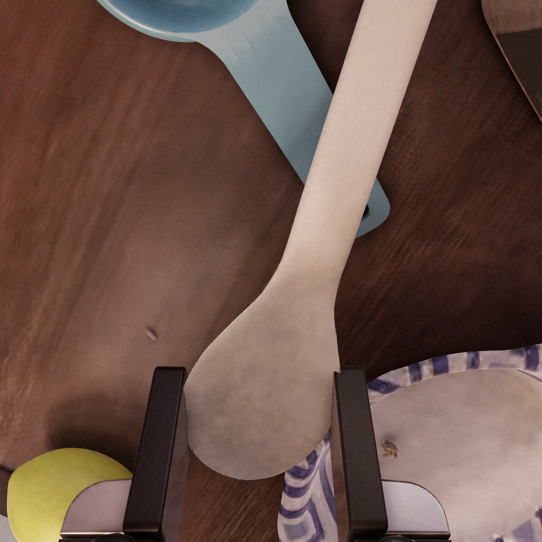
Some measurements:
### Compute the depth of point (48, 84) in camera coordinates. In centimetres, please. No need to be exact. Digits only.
17

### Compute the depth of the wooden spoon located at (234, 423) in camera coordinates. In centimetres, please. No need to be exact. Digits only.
13

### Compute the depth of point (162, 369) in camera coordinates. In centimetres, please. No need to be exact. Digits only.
12

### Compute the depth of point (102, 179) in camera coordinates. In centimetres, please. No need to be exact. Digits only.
19

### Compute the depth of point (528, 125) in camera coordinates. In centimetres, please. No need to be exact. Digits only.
18

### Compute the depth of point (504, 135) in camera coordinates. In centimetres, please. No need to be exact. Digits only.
18

